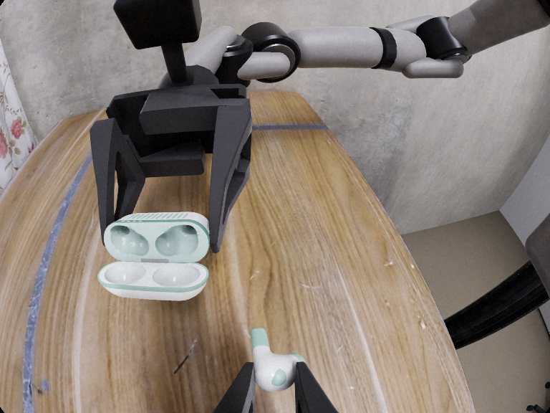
Input: The spot at pixel x=445, y=311 — depth? (Unit: mm)
Output: 1035 mm
Input: Find the distance between the spot at pixel x=176, y=8 and the camera. (Unit: mm)
Output: 78 mm
Input: checking depth order, the white earbud case @ x=165, y=250 or the spot at pixel x=291, y=236 nearer the camera?
Output: the white earbud case @ x=165, y=250
Input: Tell me how far into the scene the spot at pixel x=396, y=77 sits, measured from the camera. (Unit: mm)
Output: 617 mm
